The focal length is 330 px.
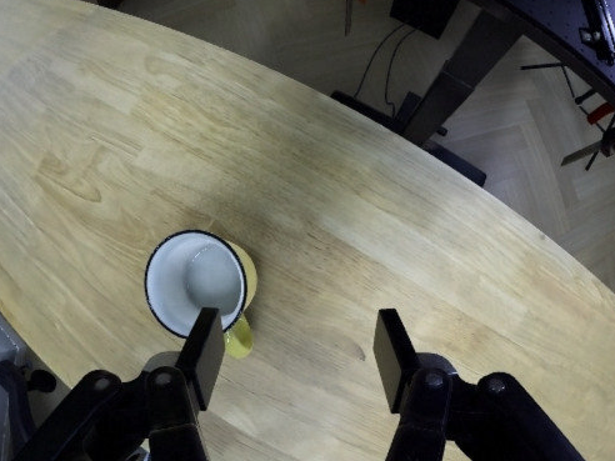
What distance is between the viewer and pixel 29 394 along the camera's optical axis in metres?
1.022

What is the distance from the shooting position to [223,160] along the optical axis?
361 mm

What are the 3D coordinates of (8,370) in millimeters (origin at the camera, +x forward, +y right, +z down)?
(832, -1164, 560)

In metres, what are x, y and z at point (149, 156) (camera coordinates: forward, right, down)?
(0.364, -0.192, -0.089)

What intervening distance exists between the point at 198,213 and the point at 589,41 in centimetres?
56.2

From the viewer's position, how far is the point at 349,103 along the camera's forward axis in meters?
1.041

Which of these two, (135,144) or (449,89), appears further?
(449,89)

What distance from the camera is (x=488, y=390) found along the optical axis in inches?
2.93

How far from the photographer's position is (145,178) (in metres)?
0.362

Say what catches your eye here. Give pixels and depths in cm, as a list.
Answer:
- yellow cup [173, 265]: 30.9 cm

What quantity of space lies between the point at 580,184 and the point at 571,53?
1.073 metres

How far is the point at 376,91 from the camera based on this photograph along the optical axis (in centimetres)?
107.7

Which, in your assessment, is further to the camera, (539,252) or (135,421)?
(539,252)

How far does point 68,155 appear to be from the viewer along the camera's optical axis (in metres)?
0.368

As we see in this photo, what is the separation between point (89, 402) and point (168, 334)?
0.310m

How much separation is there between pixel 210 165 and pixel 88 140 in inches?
7.60

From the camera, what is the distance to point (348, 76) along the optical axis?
1.083m

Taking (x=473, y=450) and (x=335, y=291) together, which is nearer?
(x=473, y=450)
